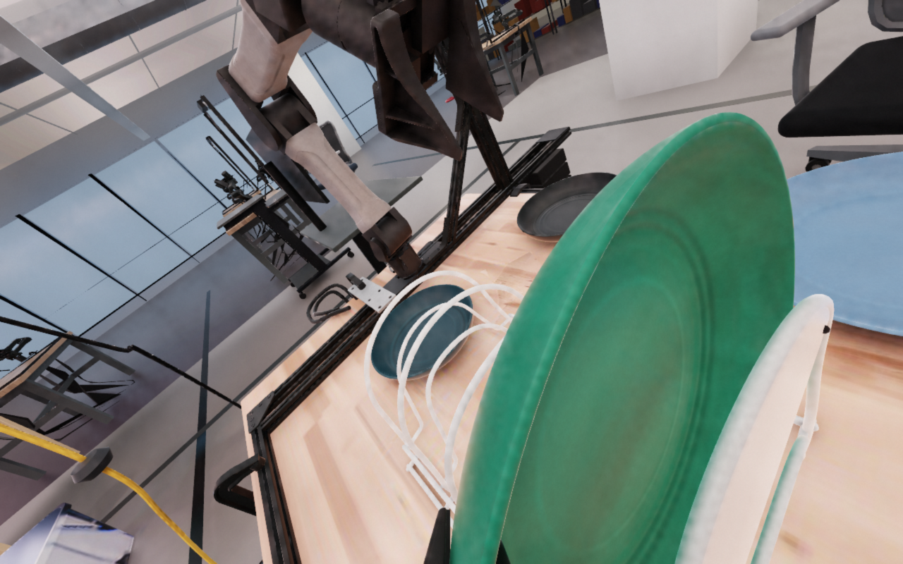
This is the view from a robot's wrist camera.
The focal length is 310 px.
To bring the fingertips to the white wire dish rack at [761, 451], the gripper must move 0.091 metres right, 0.013 metres up and 0.013 metres forward.
